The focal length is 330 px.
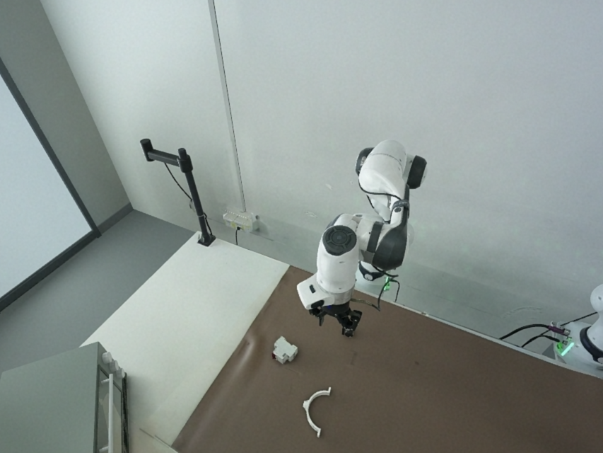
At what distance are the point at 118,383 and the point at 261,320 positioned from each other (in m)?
0.524

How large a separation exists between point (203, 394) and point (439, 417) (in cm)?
75.4

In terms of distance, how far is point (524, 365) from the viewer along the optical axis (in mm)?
1182

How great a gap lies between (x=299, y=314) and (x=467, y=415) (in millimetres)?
631

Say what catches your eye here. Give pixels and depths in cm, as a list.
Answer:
- white circuit breaker (289, 352): 116.4 cm

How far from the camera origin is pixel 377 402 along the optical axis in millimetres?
1082

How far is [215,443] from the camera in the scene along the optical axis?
99.0 cm

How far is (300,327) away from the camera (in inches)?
50.48

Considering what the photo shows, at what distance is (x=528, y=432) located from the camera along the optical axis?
40.41 inches

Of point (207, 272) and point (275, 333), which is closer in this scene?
point (275, 333)

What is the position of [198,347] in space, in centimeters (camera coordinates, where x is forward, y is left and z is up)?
(122.3, 38.6, -45.2)

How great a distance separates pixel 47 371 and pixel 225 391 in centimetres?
52.8

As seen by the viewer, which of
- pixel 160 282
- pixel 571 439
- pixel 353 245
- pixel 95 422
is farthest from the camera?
pixel 160 282

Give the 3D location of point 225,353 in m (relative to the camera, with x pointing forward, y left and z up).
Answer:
(1.206, 0.278, -0.467)

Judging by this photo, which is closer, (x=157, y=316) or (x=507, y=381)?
(x=507, y=381)

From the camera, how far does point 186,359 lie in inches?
46.71

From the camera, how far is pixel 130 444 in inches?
38.92

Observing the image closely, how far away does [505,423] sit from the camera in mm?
1043
